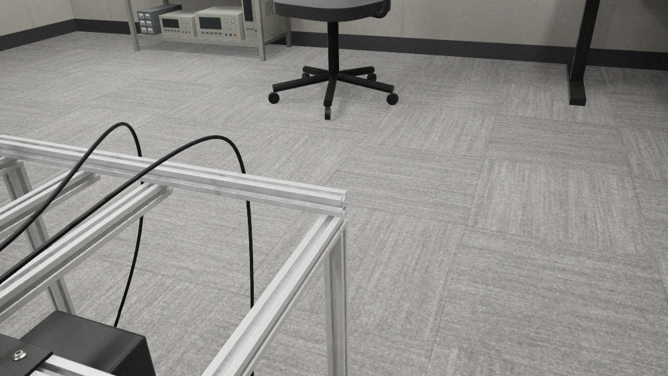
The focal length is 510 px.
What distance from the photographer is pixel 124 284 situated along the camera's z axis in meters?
1.32

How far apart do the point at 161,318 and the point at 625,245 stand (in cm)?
125.6

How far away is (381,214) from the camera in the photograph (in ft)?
5.23

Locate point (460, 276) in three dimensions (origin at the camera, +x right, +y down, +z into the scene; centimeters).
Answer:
(32.8, 23.0, 131.7)

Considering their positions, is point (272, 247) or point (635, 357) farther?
point (272, 247)

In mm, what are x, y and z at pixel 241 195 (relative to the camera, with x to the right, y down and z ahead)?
(-95, 8, 516)

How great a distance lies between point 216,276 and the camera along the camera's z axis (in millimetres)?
1339

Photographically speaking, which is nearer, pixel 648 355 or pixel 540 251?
pixel 648 355

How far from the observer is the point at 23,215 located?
52.6cm

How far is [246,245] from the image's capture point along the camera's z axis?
1460mm

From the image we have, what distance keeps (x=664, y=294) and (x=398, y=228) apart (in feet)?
2.27

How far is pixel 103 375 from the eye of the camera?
30.0cm

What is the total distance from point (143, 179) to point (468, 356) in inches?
31.94

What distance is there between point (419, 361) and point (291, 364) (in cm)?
27.2

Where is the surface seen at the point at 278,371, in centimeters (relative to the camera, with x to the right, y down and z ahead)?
(-11.5, 38.3, 105.7)

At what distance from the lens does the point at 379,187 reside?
1747mm

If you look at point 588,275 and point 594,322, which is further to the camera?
point 588,275

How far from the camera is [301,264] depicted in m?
0.42

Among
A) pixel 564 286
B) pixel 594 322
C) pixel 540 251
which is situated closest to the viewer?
pixel 594 322

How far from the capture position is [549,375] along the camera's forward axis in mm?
1034

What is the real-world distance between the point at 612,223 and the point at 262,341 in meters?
1.45

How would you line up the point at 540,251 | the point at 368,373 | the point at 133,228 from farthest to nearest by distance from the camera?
the point at 133,228 > the point at 540,251 > the point at 368,373

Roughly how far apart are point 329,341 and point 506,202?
1.22 metres
